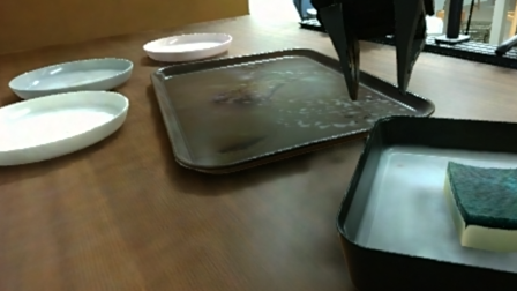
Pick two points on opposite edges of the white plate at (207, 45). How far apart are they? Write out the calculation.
Real size ≈ 17.0 cm
Edges: (145, 51), (230, 43)
Apparent size = √((230 - 145)² + (51 - 43)²) = 85 px
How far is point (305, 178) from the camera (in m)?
0.35
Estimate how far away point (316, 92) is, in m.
0.55
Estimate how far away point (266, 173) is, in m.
0.36
